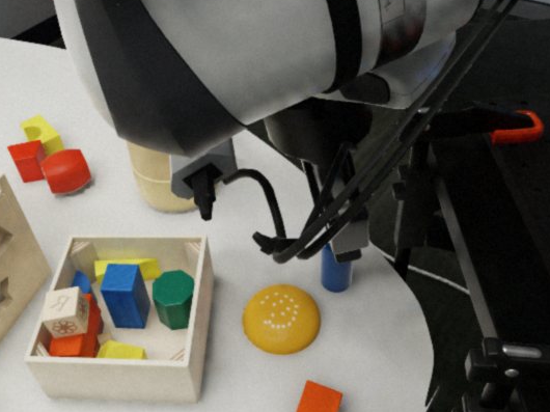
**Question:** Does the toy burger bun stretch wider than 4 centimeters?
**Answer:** yep

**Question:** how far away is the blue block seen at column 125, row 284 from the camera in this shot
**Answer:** approx. 49.2 centimeters

